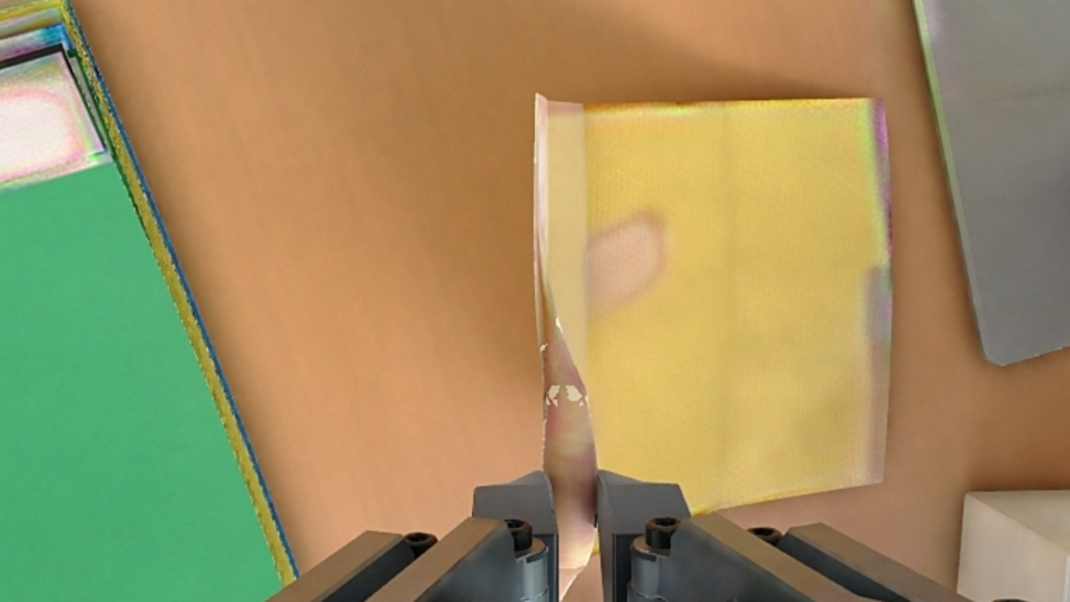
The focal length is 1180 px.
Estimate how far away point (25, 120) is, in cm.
34.2
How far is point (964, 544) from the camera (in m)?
0.46
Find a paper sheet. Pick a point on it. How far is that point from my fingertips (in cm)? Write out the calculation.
Where the fingertips would meet: pixel (567, 476), depth ≈ 23.1 cm
Paper sheet: pixel (773, 345), depth ≈ 42.2 cm
Ahead = object depth - fingertip depth = 42.2 - 23.1 = 19.1 cm
Right of the fingertips ≈ 7.6 cm
Down from the fingertips ≈ -1.4 cm
Total distance = √(ahead² + right² + down²) = √(19.1² + 7.6² + (-1.4)²) = 20.6 cm
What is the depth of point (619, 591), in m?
0.17
